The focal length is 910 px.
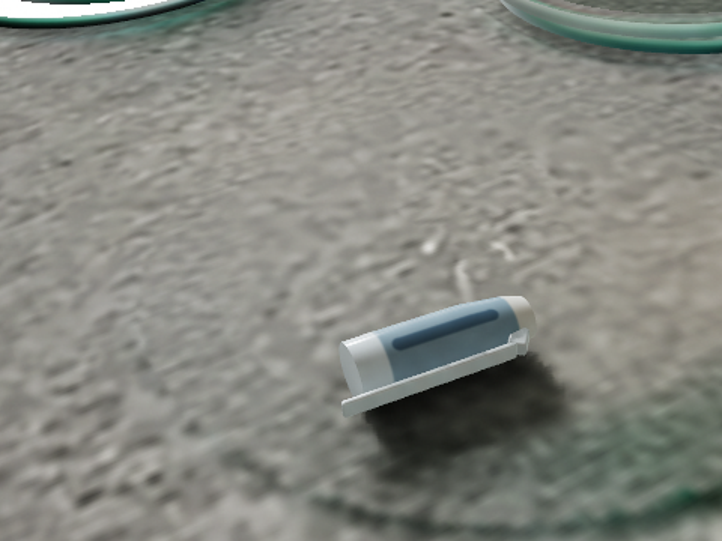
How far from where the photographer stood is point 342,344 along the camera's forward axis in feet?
0.555

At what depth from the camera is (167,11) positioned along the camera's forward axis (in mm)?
330

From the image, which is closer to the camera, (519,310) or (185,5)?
(519,310)

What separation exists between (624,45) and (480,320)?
146 mm

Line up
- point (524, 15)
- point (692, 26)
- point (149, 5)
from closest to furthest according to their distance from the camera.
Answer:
point (692, 26), point (524, 15), point (149, 5)

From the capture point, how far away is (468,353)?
0.169 meters

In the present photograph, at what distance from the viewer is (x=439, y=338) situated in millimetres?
167

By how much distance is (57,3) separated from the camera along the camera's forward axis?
0.331m

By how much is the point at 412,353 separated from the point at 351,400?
1.5cm

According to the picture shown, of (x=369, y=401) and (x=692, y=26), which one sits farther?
(x=692, y=26)

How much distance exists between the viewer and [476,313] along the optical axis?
6.74 inches

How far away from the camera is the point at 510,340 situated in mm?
170

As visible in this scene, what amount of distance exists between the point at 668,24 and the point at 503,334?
0.146 metres

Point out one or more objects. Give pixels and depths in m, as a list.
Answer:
- clear glass disc (673, 44): 0.274 m

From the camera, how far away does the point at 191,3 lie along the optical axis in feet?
1.096

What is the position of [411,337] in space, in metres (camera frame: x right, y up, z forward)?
(0.009, -0.012, 0.167)

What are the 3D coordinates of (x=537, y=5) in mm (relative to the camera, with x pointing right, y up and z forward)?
(56, 84, 290)
